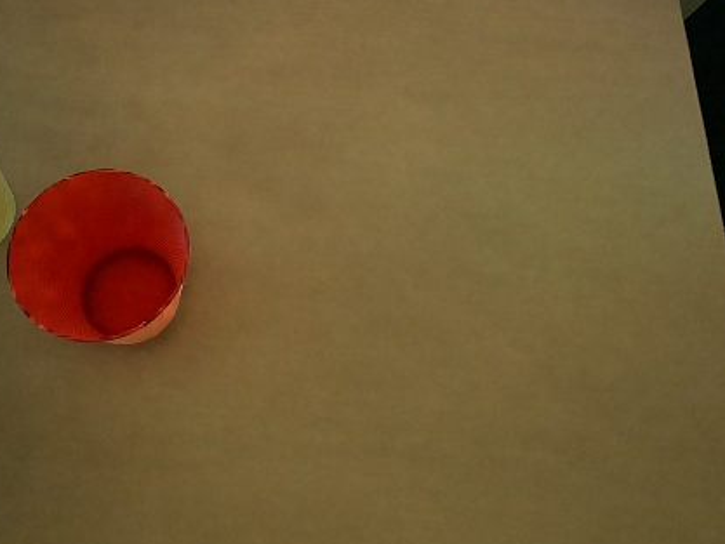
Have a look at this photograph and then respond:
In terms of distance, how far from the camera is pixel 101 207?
0.257 metres

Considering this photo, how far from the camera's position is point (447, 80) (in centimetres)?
38.3

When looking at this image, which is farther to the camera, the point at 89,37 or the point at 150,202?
the point at 89,37

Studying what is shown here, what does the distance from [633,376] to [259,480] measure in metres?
0.210

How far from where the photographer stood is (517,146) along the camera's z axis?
14.92 inches

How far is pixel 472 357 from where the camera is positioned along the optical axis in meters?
0.335

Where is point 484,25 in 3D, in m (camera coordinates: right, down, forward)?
(0.082, -0.172, 0.401)

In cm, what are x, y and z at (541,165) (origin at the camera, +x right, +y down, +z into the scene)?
(10.8, -6.9, 37.9)

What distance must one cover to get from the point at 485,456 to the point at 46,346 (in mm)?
237

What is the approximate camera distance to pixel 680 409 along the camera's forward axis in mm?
353

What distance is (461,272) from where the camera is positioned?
1.141 ft

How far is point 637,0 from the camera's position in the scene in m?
0.433

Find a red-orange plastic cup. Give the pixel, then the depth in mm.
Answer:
[98, 280], 296 mm

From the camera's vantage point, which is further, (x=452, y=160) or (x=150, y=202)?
(x=452, y=160)

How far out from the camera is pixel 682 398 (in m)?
0.355

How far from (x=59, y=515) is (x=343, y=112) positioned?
0.274 m

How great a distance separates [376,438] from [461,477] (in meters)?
0.046

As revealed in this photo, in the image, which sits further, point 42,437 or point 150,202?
point 42,437
